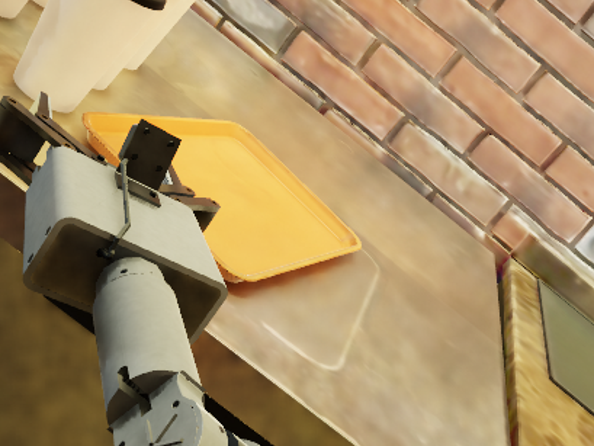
Does the white cup seen at x=67, y=73 or the mat seen at x=588, y=368 sit farther from the camera? Return JSON.
Answer:
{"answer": "mat"}
From where the camera is, is point x=160, y=144 the more distant one compared to point x=135, y=84? Return JSON.
Answer:
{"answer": false}
Estimate how far from the lens point x=201, y=135 is. In mm, please. Return JSON.
Answer:
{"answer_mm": 962}
Which is nearer to us in this shot, point x=186, y=163 or point x=129, y=16? Return JSON.
Answer:
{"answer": "point x=129, y=16"}
Measure how far point x=201, y=135 and the mat seen at x=588, y=368 are from each other. In mm, please. Return JSON.
Answer:
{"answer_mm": 651}
What's the depth of point x=233, y=45 in this frame? In mm, please. Return JSON.
Answer:
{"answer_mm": 1383}
Can you tell how far point x=440, y=223 is from the camera? In mm, please. Return JSON.
Answer:
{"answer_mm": 1347}
